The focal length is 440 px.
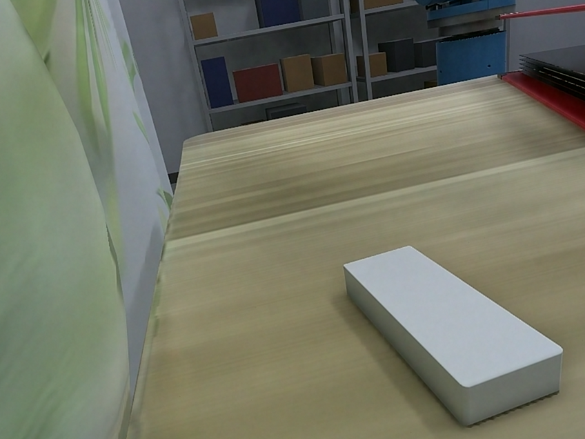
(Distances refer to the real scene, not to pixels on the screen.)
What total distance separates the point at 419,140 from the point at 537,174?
10.0cm

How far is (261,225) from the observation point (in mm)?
191

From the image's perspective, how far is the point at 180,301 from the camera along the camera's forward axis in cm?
13.9

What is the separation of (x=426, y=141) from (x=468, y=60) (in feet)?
1.518

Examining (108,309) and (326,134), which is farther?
(326,134)

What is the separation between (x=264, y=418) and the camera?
0.089m

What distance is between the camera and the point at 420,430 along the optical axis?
0.263 ft

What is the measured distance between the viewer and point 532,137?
24.9cm

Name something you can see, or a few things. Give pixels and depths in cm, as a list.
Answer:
- white eraser (444,352): 8.5 cm

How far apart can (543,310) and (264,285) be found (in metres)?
0.077

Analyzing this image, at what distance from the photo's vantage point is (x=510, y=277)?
122 mm

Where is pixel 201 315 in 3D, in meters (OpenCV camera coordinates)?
(-0.027, 0.028, 0.129)

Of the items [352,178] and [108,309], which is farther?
[352,178]

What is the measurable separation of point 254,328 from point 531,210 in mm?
110

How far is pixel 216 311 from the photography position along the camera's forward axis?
13.0 cm

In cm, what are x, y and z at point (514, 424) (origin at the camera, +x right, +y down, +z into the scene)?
(3.9, 3.6, 7.8)

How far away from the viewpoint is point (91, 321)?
85mm

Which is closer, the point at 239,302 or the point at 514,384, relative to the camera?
the point at 514,384
